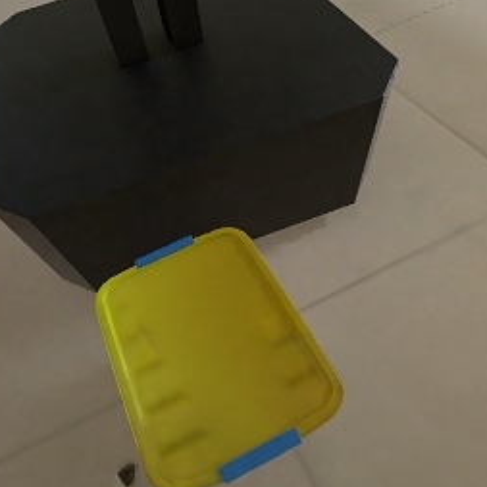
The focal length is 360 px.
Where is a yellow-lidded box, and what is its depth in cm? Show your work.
Location: (270, 451)
Opposite edges: (221, 477), (298, 435)
Apparent size = √((298 - 221)² + (477 - 435)²) = 88 px
Real size ≈ 8.3 cm
Depth = focal length · real size / apparent size = 360 · 8.3 / 88 = 34.0 cm
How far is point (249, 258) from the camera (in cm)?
46.1
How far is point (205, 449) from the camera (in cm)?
35.6
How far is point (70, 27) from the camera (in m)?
0.682
